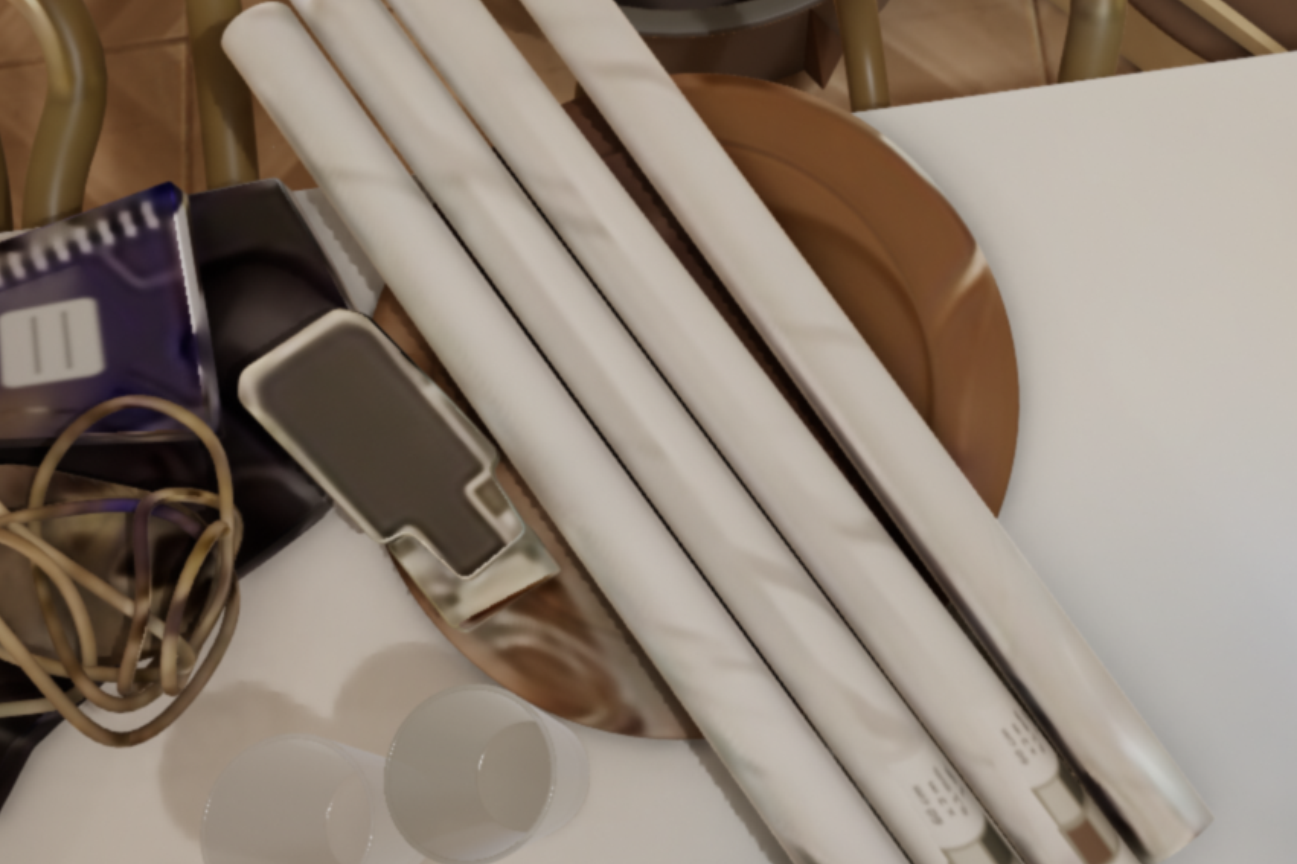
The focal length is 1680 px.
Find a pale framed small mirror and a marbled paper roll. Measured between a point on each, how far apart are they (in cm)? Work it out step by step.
Pale framed small mirror: pixel (427, 456), depth ≈ 77.7 cm
Marbled paper roll: pixel (666, 613), depth ≈ 72.2 cm
Offset across the image ≈ 13.0 cm
Depth offset = 77.7 - 72.2 = 5.5 cm
Distance = √(offset across the image² + depth offset²) = √(13.0² + 5.5²) = 14.1 cm
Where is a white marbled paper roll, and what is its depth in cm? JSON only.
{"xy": [471, 203], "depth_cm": 78.9}
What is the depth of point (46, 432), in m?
0.799
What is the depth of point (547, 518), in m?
0.779
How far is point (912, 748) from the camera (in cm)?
70.1
